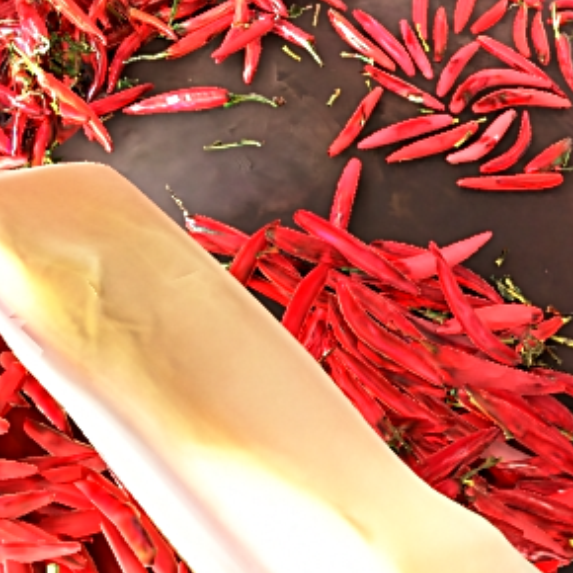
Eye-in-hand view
[request] Give me the direct distance from the surface at (299, 502) to the surface at (249, 445).
A: 5 millimetres B: 12 millimetres C: 25 millimetres
[reply] C
[request] Give me the direct distance from the surface at (72, 149) to the surface at (257, 492).
A: 294 millimetres B: 185 millimetres C: 467 millimetres D: 743 millimetres
[reply] C
[request] Give me the direct distance from the surface at (83, 325) to the surface at (492, 402).
A: 184 millimetres B: 122 millimetres C: 278 millimetres
[reply] C
[request] Is the distance from the camera to the surface at (249, 445) smaller than the distance from the camera to the surface at (492, 402)?
A: Yes B: No
[reply] A
[request] Tell me how far into the scene the surface at (83, 325) sits, measured from the camera.
A: 191 millimetres B: 92 millimetres
[reply] A
[request] From this vantage point, how far off is the surface at (299, 502)?
A: 159 millimetres B: 345 millimetres C: 234 millimetres
[reply] A
[request] What's the distance from my viewpoint to the surface at (257, 492)?
A: 159 millimetres B: 104 millimetres
[reply] A
